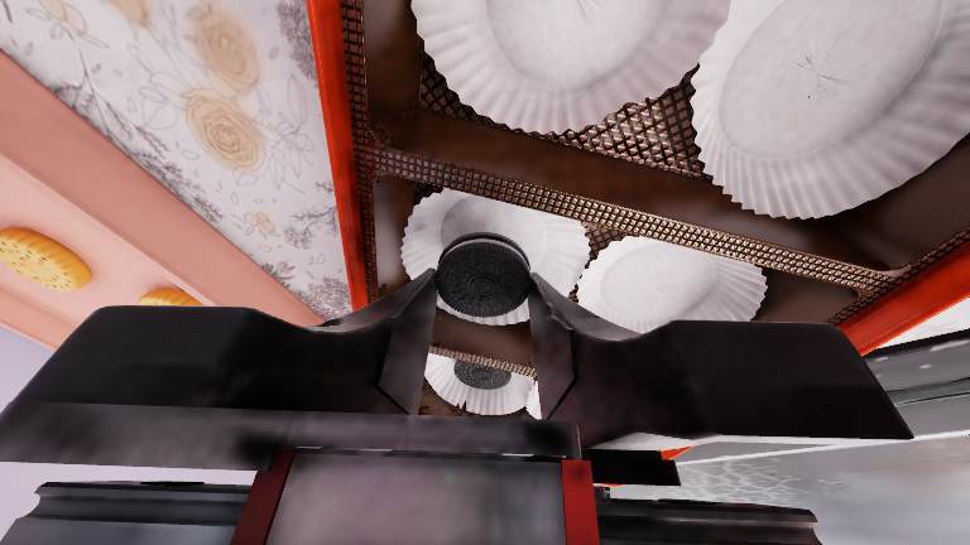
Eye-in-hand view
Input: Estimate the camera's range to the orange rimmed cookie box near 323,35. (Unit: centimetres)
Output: 7.4
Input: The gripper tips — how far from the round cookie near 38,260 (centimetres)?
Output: 29.5
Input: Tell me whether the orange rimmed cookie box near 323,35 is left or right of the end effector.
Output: left
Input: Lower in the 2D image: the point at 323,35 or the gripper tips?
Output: the gripper tips
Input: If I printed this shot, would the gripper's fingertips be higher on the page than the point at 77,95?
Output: no
